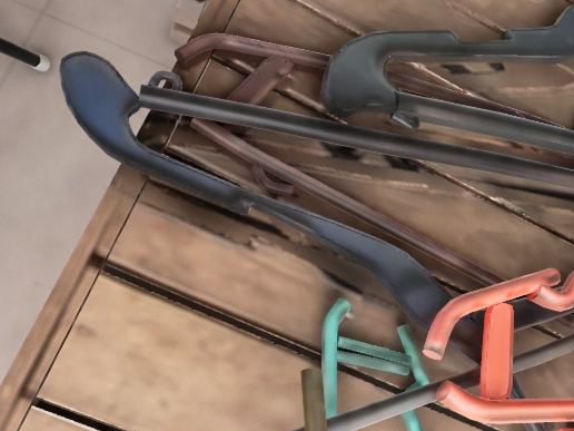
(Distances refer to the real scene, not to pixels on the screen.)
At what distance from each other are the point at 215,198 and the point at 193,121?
3.5cm

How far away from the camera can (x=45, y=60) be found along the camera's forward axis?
58.3 centimetres

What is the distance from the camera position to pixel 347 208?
0.246 meters

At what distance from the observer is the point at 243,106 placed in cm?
23.7

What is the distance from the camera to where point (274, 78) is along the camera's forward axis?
0.841 feet

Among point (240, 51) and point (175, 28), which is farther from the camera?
point (175, 28)

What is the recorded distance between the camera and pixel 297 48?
0.869ft

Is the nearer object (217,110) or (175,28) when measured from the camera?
(217,110)

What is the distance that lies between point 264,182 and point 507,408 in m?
0.121

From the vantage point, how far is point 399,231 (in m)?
0.249

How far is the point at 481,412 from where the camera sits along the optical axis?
0.204 metres

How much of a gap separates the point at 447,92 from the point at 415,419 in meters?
0.147

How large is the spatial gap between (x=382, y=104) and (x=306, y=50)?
4.3cm

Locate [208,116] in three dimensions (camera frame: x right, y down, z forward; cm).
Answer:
(-3.0, -3.8, 23.4)

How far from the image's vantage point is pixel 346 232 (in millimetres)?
235

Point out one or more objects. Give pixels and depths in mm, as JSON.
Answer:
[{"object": "maroon hanger", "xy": [238, 148], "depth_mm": 239}, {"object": "teal hanger", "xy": [328, 349], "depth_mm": 222}, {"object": "black pole", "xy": [26, 56], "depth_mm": 561}, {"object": "coral hanger", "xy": [560, 410], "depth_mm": 216}, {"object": "dark blue hanger", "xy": [104, 85], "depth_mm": 225}]

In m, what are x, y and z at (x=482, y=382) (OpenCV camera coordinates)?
(0.069, 0.059, 0.213)

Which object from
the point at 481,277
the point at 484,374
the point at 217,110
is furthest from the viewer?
the point at 481,277
